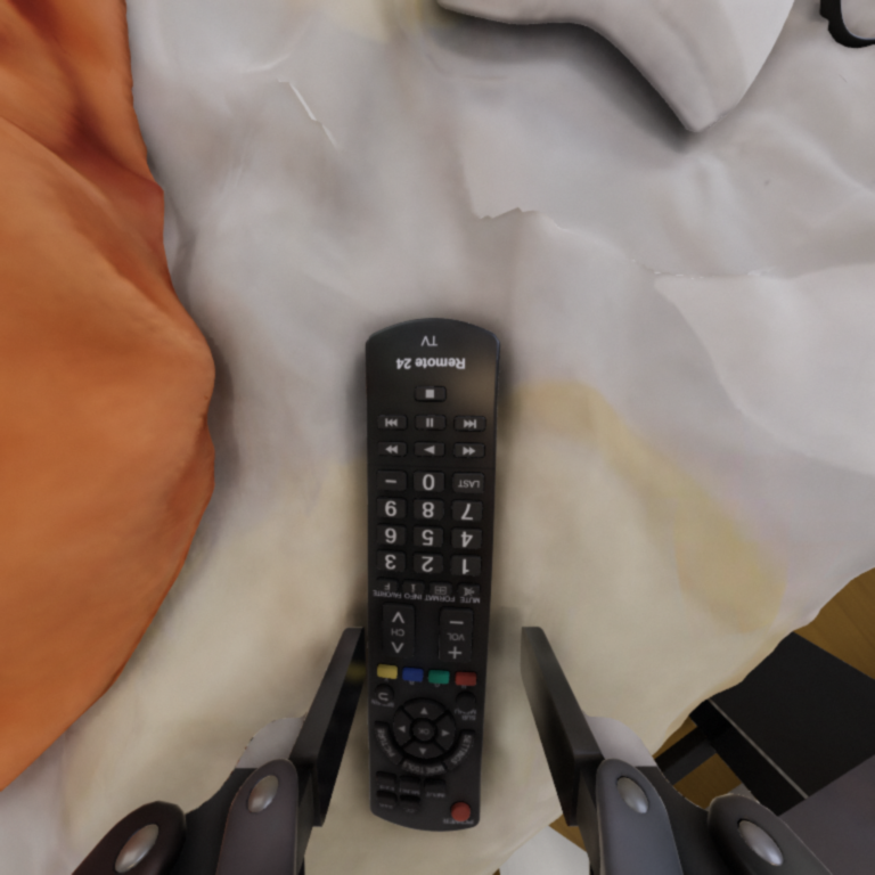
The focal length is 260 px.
gap fingertips the point at (506, 210): 16.8 cm
Euclidean distance to the point at (335, 362) from fingertips: 11.5 cm
the point at (853, 342) alignment move from the tool axis: right 17.4 cm, up 11.7 cm
TCP approach offset of the point at (853, 342): 2.3 cm
